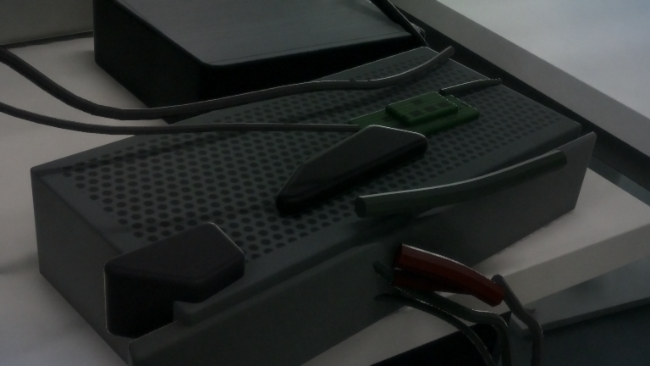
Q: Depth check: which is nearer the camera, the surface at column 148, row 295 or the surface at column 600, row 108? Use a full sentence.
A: Between the surface at column 600, row 108 and the surface at column 148, row 295, the nearer to the camera turns out to be the surface at column 148, row 295.
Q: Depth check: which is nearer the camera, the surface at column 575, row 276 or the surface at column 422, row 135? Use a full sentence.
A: Between the surface at column 422, row 135 and the surface at column 575, row 276, the nearer to the camera turns out to be the surface at column 422, row 135.
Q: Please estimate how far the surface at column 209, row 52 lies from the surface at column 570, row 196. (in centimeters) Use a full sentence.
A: Between the surface at column 209, row 52 and the surface at column 570, row 196, the distance is 19.4 centimeters.
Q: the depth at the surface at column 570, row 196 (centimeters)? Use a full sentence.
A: The surface at column 570, row 196 appears at a camera distance of 42.0 centimeters.
